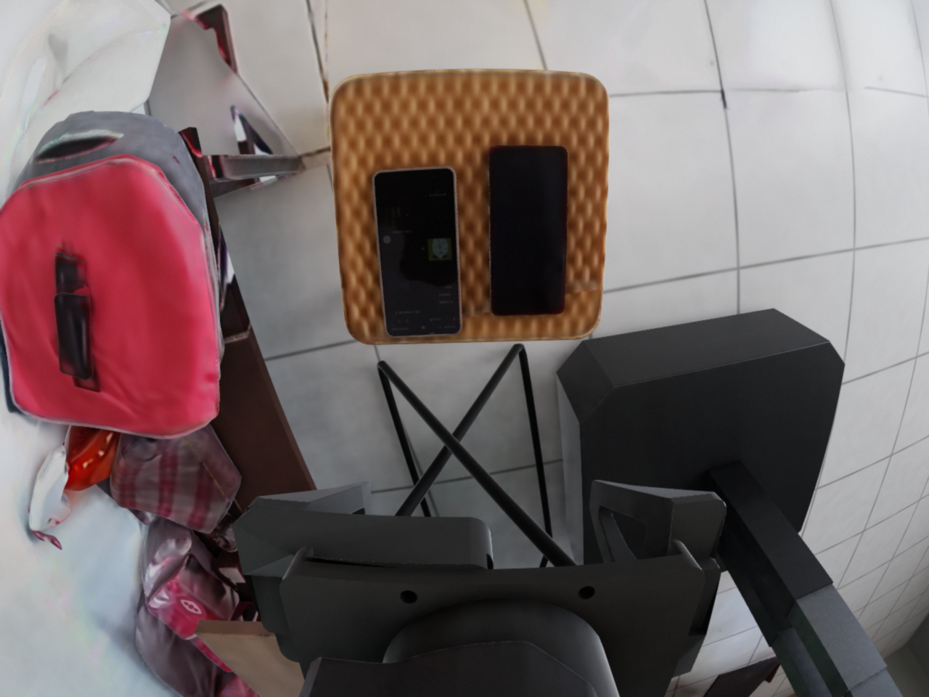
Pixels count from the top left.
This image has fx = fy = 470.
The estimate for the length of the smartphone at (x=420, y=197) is 6.6 inches.
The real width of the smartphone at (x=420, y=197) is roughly 3.1 inches.
